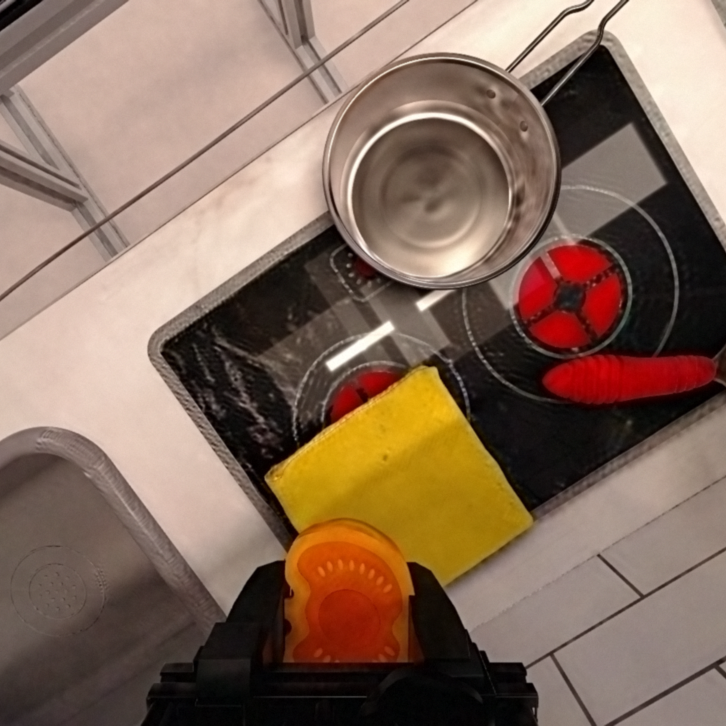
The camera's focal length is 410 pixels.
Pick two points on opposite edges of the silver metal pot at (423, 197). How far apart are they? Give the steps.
Physical size ≈ 8.8 cm
Edge pixels: (357, 86), (561, 157)
Size in the image = √((561 - 357)² + (157 - 86)²) = 216 px
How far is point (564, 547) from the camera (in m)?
0.22
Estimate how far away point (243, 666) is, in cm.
10.0
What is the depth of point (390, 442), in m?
0.21
